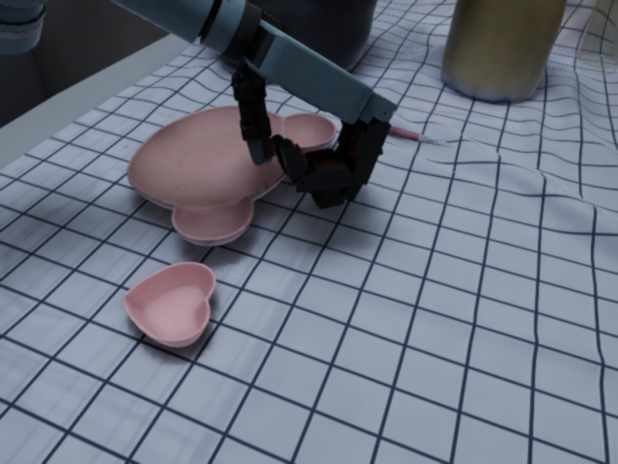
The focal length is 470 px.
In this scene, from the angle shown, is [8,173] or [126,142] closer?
[8,173]

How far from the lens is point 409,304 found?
0.385 m

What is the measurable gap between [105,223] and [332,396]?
267 millimetres

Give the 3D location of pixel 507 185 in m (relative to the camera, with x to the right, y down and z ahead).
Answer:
(0.210, -0.049, 0.501)

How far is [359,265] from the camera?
418 millimetres

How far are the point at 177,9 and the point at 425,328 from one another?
290mm

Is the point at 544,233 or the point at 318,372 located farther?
the point at 544,233

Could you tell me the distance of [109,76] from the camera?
0.676 m

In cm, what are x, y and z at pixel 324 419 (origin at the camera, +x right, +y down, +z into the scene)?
(1.1, 12.4, 31.5)

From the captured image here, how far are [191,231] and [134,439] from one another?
0.177 metres

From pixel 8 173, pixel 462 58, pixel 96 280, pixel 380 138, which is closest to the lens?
pixel 380 138

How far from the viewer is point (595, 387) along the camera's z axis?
340 mm

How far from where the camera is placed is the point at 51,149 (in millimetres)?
528

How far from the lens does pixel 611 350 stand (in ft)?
1.191

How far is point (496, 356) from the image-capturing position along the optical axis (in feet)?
1.167

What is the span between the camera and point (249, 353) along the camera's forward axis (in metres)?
0.350

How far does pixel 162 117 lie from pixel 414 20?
0.536m
